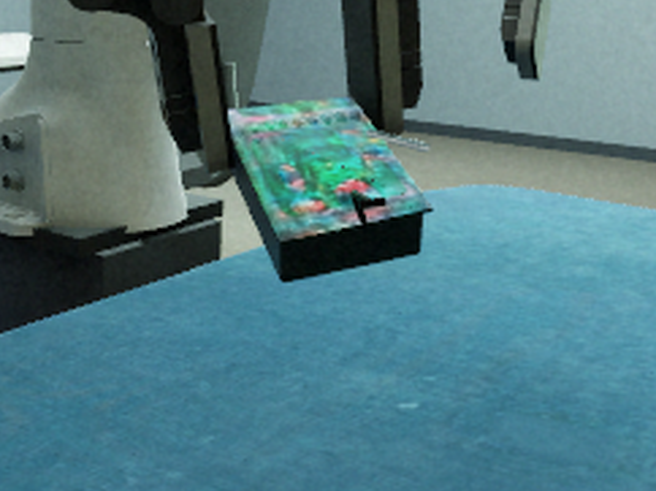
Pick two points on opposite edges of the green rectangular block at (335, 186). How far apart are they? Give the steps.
Real size ≈ 4.0 cm
Endpoints: (241, 197), (411, 178)
Apparent size = √((411 - 241)² + (197 - 178)²) = 171 px
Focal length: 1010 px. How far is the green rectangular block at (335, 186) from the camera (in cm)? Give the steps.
Distance = focal length · real size / apparent size = 1010 · 4.0 / 171 = 23.6 cm
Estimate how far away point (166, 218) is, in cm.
77.1
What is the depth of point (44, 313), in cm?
75.7
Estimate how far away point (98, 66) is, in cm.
74.1
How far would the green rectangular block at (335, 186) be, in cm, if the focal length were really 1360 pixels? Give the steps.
Distance = focal length · real size / apparent size = 1360 · 4.0 / 171 = 31.8 cm
